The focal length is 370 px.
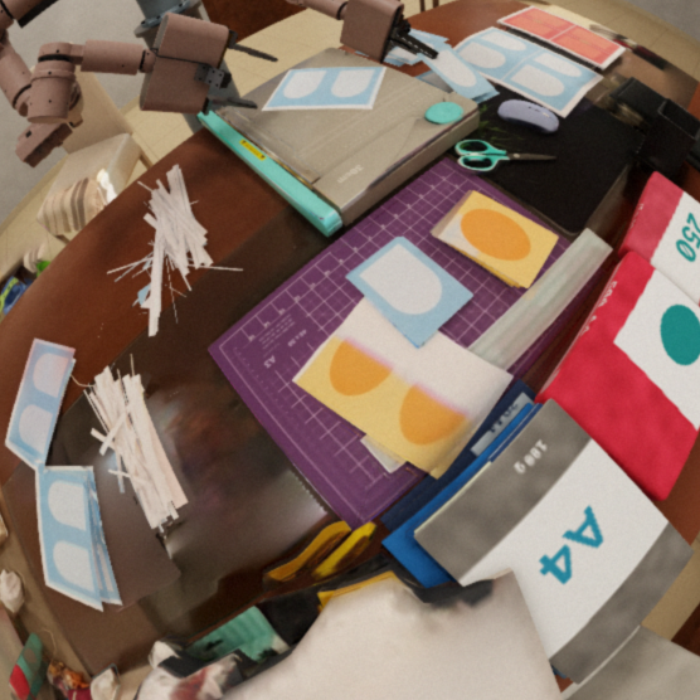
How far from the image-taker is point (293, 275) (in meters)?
0.477

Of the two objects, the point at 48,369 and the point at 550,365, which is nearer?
the point at 550,365

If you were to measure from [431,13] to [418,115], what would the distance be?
600 mm

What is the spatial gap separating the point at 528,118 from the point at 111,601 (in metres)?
0.998

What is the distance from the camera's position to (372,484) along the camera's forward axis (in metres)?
0.382

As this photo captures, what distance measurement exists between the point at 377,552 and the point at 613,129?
78.9 centimetres

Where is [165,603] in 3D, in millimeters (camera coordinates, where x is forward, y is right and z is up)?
(365, -237, -342)

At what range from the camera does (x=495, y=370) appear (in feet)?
1.285

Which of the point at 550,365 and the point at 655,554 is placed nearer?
the point at 655,554

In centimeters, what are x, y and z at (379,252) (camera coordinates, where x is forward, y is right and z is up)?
(46.6, 3.9, 12.7)

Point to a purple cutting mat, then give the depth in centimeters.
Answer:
[311,310], 45.7 centimeters

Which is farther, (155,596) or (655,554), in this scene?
(155,596)

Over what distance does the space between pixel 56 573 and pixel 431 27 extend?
1396 millimetres

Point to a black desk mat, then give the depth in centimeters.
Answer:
[593, 146], 47.1 centimeters

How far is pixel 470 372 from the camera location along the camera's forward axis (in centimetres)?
39.7

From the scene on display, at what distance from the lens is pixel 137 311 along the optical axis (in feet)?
1.664

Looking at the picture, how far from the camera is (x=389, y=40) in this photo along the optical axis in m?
0.516

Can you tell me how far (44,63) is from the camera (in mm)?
232

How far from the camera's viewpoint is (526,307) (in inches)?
16.12
